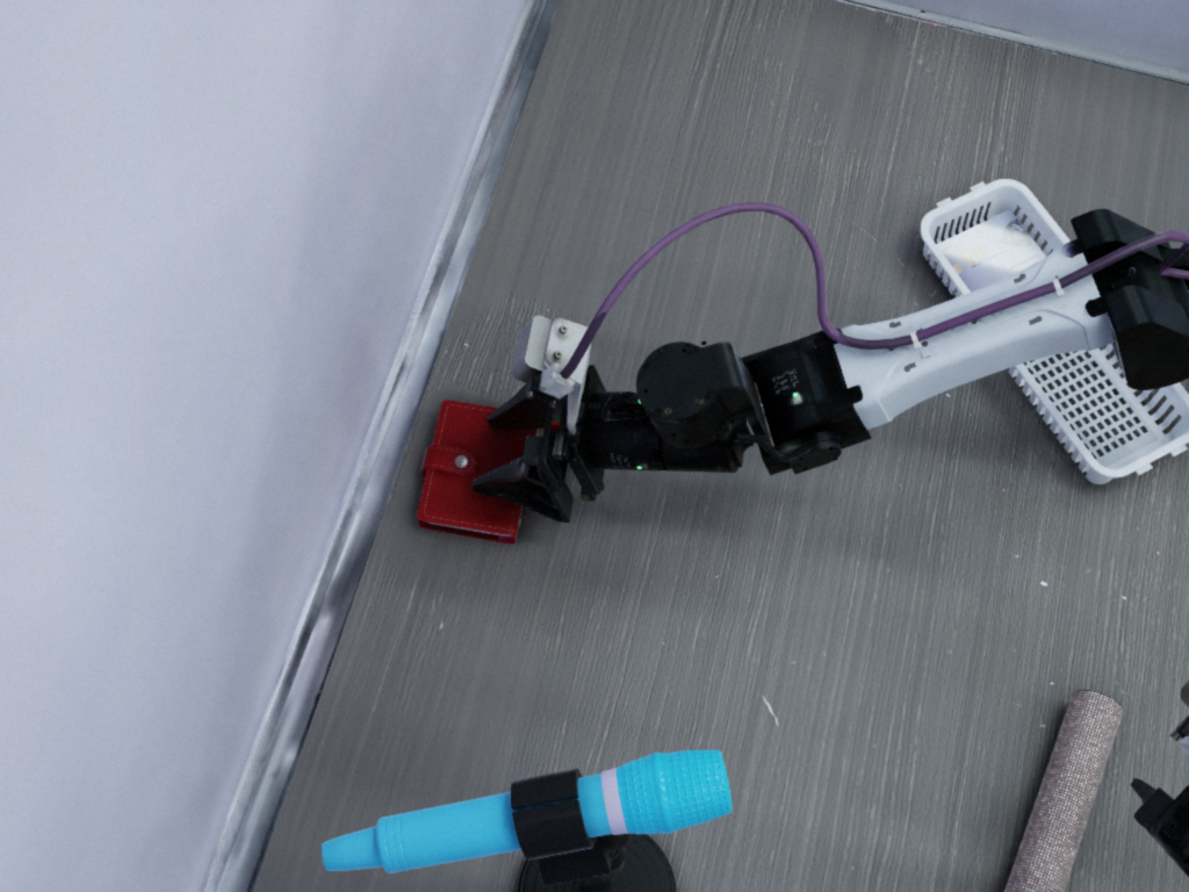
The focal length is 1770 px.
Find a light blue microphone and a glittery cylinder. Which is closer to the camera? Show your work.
Light blue microphone: pixel (672, 783), depth: about 98.5 cm
Glittery cylinder: pixel (1044, 841), depth: about 123.5 cm
Comparison: 98.5 < 123.5
Closer: light blue microphone
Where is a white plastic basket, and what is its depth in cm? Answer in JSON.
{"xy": [1133, 450], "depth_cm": 141.5}
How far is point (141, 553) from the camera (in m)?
0.930
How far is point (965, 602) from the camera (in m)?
1.355
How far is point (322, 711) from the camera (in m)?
1.294
